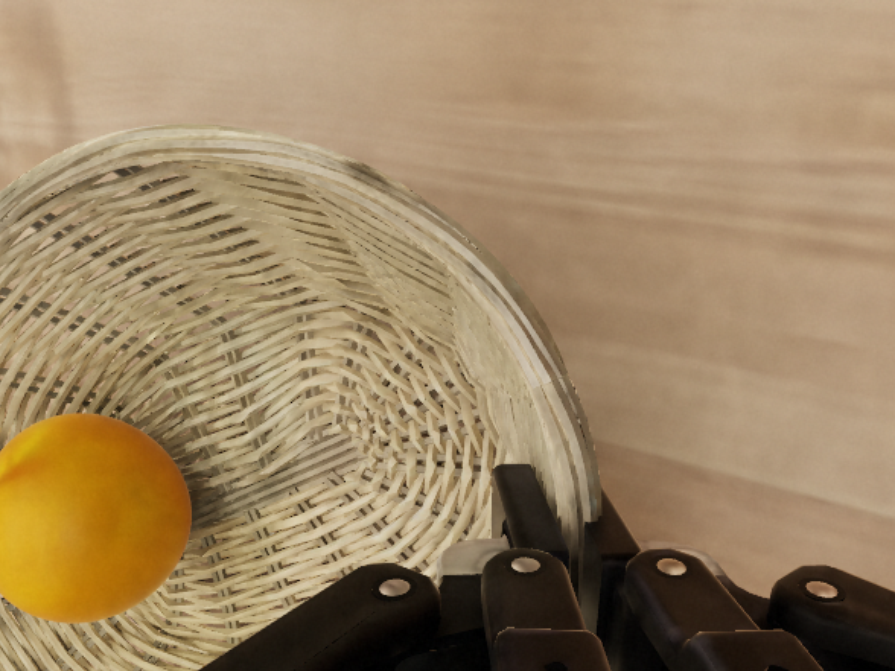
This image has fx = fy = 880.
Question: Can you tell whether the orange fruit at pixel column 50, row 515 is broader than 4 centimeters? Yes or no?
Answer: yes

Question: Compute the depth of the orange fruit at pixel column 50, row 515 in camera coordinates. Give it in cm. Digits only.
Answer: 21.2

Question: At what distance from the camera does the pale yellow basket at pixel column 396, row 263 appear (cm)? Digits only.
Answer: 16.5

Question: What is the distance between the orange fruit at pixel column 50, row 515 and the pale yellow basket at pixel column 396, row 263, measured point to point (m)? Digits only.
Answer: 0.109

